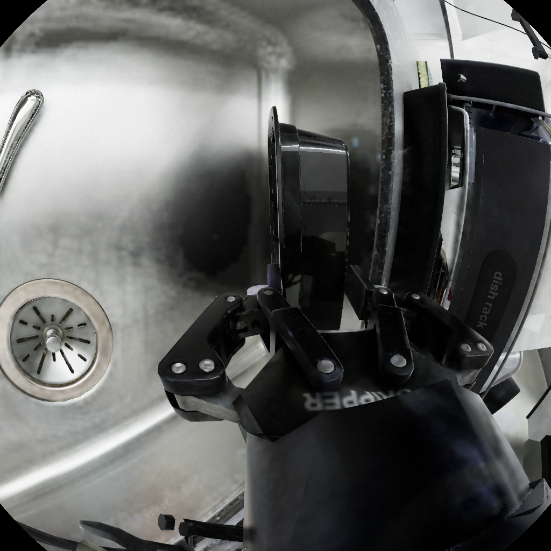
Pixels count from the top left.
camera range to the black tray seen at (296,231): 6 in
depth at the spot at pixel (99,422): 7 in
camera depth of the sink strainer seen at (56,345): 6 in
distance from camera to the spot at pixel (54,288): 5 in
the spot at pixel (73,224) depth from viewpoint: 5 in
